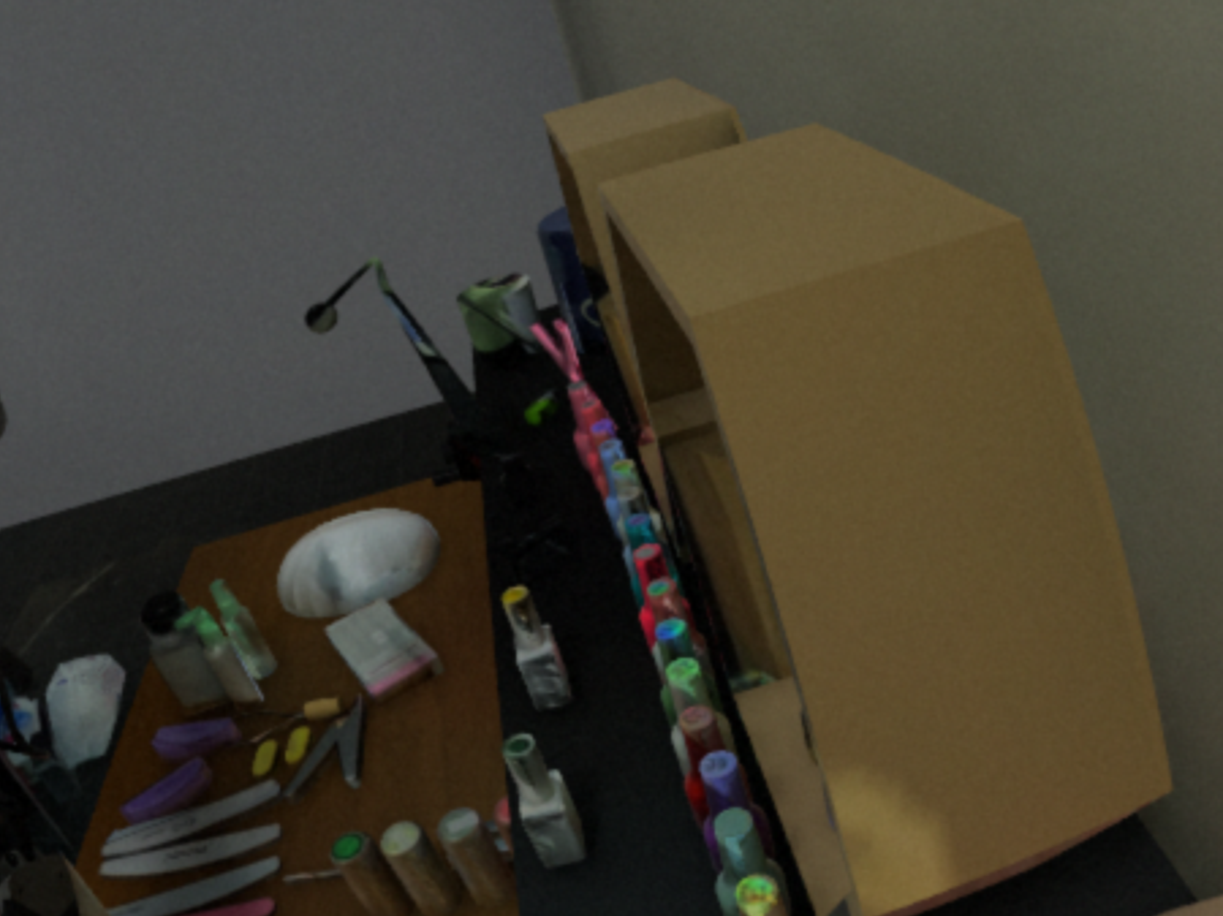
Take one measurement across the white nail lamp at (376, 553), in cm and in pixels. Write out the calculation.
Physical size ≈ 19.0 cm
Opposite edges: (277, 587), (437, 534)
Apparent size = √((437 - 277)² + (587 - 534)²) = 169 px
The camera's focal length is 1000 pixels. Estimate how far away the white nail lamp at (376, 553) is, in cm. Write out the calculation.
Distance from the camera = focal length × physical size / apparent size = 1000 × 19.0 / 169 = 112.4 cm
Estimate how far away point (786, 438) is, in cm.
25.4
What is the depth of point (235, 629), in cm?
93.6
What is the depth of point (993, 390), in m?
0.254
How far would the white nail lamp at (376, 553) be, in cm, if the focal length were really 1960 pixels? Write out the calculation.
Distance from the camera = focal length × physical size / apparent size = 1960 × 19.0 / 169 = 220.4 cm
